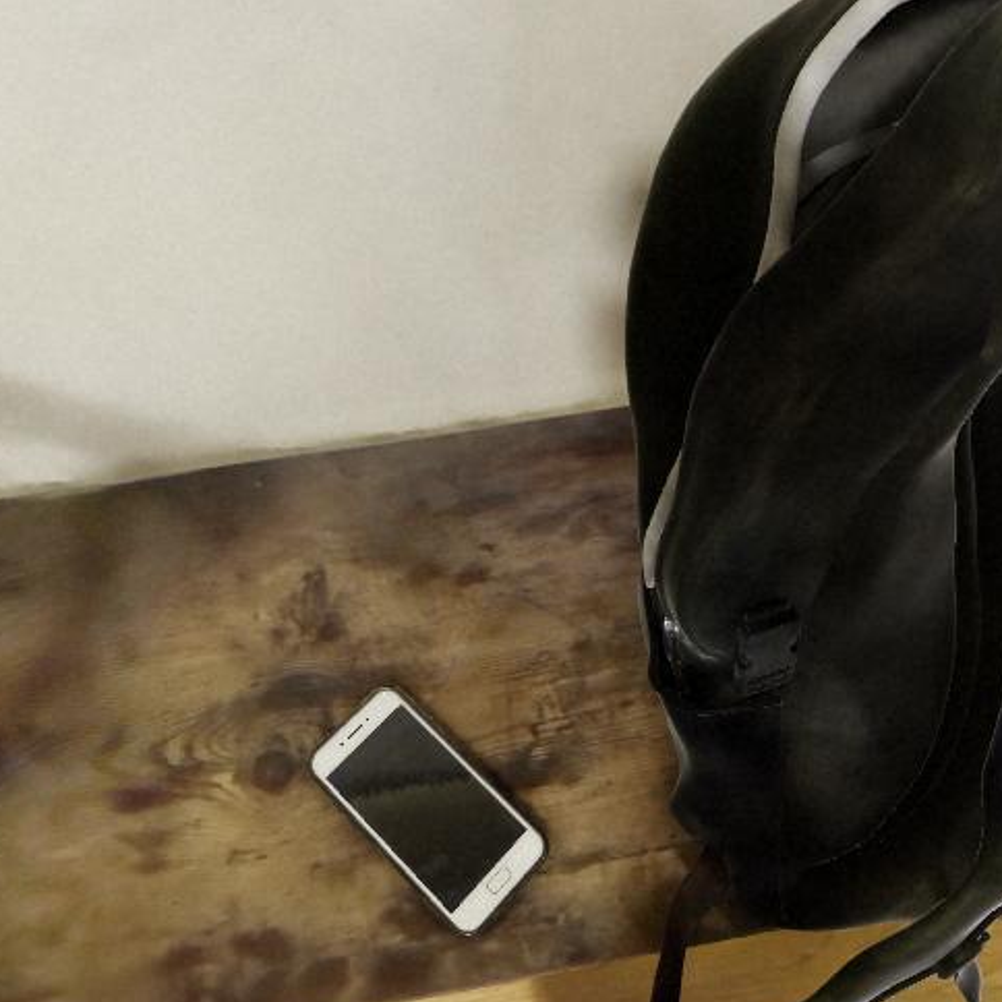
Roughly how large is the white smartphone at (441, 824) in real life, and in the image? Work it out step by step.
Physical size ~ 14.1 cm
Opposite edges: (339, 722), (513, 896)
Size in the image = sqrt((513 - 339)**2 + (896 - 722)**2) = 246 px
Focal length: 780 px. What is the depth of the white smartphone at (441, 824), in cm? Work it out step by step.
Distance from the camera = focal length * physical size / size in the image = 780 * 14.1 / 246 = 44.7 cm
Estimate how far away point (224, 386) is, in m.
0.509
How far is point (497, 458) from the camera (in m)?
0.549
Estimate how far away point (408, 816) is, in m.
0.442
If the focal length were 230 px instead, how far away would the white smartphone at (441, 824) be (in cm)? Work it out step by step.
Distance from the camera = focal length * physical size / size in the image = 230 * 14.1 / 246 = 13.2 cm
